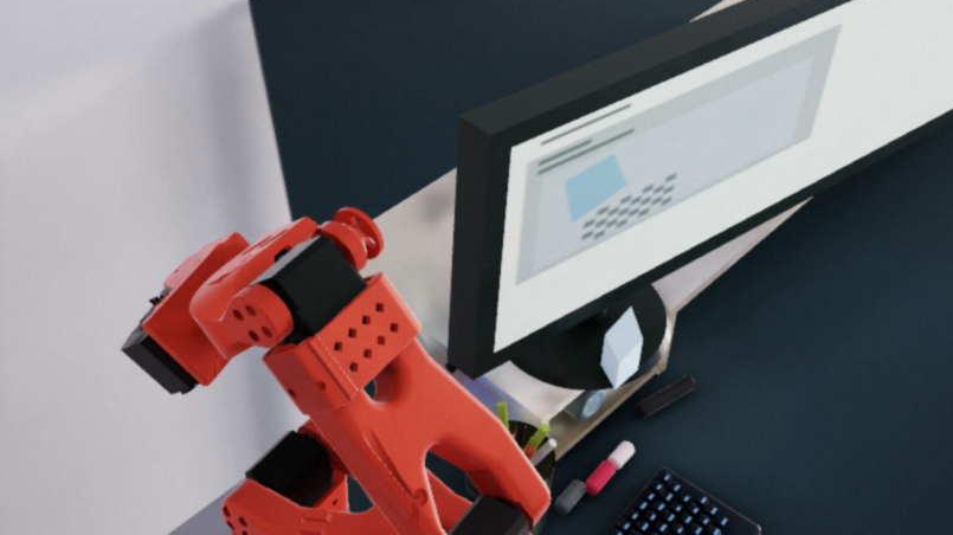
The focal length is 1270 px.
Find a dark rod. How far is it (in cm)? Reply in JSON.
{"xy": [658, 403], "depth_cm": 89.7}
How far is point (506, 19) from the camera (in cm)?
125.2
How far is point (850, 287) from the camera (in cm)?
101.7
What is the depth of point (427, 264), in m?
0.891
